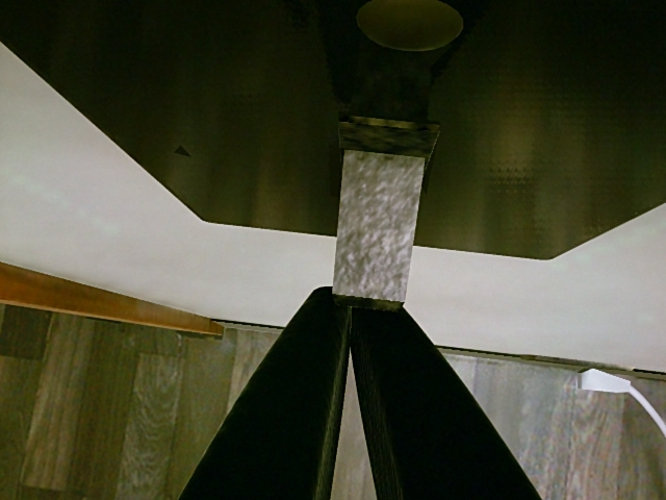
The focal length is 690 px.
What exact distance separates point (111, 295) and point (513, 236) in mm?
459

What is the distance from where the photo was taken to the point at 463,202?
89 mm

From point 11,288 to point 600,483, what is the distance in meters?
0.82

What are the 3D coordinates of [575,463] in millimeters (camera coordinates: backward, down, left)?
(-930, 286, -326)

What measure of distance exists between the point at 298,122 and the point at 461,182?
0.077 ft

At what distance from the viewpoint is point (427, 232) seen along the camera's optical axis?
4.42 inches

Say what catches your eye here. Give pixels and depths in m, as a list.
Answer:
- mottled rectangular block (387, 231): 0.070 m
- white power plug (605, 381): 0.790 m

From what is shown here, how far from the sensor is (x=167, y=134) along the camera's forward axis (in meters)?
0.07

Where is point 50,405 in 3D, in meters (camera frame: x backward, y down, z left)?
(-0.964, 0.216, 0.393)

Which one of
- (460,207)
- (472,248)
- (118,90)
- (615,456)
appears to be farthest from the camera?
(615,456)

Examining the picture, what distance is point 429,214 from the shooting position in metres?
0.10

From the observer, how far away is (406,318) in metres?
0.08

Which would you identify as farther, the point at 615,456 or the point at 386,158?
the point at 615,456

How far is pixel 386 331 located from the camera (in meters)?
0.08

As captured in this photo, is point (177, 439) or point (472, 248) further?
point (177, 439)

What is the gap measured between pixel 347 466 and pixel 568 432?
30.3 cm

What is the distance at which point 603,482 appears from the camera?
0.93m

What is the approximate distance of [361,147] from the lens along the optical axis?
0.07m
